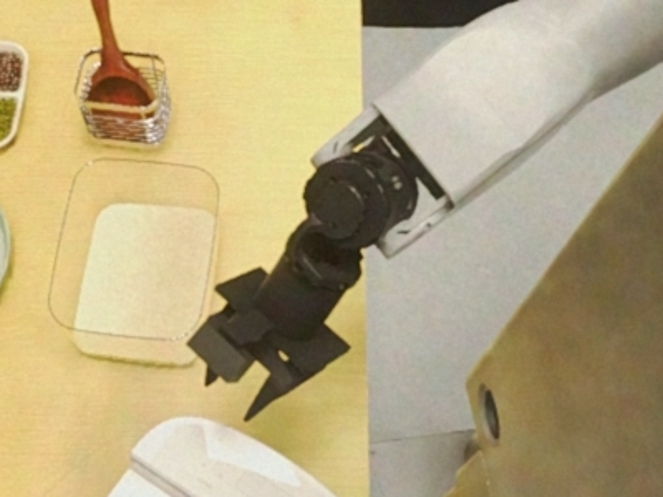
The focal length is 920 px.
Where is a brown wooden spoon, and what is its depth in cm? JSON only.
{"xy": [116, 83], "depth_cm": 111.2}
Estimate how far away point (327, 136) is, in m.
1.131
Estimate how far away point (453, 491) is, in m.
0.824
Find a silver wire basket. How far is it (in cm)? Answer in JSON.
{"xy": [156, 139], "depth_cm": 112.9}
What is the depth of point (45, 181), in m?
1.132
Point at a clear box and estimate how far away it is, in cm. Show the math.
Pixel: (169, 186)
Opposite edges: (122, 359), (147, 160)
Apparent size = sqrt((147 - 122)^2 + (359 - 160)^2) = 201 px
Physical size ≈ 21.8 cm
Distance from the camera = focal length * physical size / apparent size = 920 * 21.8 / 201 = 99.8 cm
